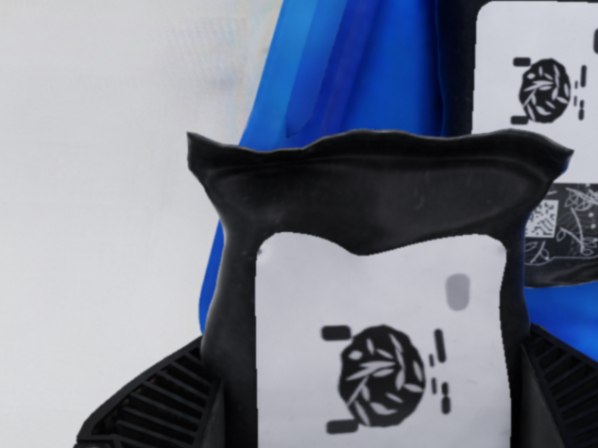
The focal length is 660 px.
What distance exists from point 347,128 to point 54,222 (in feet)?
0.507

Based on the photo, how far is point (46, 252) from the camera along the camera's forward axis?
33.3 cm

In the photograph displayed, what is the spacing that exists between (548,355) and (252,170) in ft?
0.256

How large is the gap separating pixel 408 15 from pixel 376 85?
3.0cm

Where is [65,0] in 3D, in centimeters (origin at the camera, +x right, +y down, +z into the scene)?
(-10.7, -10.3, 31.5)

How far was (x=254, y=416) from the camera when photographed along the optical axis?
0.140 m

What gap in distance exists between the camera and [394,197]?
0.495 feet

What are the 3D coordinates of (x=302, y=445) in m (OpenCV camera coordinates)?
(0.001, 0.046, 0.138)

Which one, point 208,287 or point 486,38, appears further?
point 486,38

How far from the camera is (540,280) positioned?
0.253 meters

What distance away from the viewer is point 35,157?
327 mm

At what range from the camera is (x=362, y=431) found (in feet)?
0.455

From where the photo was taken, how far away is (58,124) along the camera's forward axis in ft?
1.062

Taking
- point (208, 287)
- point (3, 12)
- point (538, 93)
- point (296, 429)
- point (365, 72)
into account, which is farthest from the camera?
point (3, 12)

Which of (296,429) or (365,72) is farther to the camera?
(365,72)

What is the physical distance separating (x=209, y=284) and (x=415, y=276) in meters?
0.081

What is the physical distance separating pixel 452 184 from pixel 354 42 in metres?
0.115

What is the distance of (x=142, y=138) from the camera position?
0.321 metres

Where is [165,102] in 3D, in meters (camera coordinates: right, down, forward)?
(-0.062, -0.057, 0.318)

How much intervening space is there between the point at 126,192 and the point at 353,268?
20.6cm

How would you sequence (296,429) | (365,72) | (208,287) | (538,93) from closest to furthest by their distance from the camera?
1. (296,429)
2. (208,287)
3. (538,93)
4. (365,72)

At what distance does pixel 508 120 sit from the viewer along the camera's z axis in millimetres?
234
